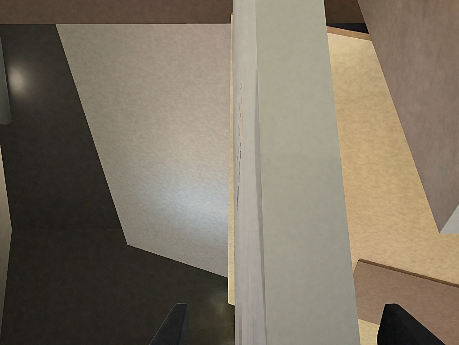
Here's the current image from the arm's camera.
Measured only along the gripper's pointing direction, how far away from the fingertips is the surface at 247,271, in centimeters? Leave out the unit.
4.7
how far r the fingers from the surface at 274,137
Answer in centimeters. Leave out the unit.
4.8
What is the fingertip distance to the surface at 267,123, in centimeters? Leave out the unit.
5.1
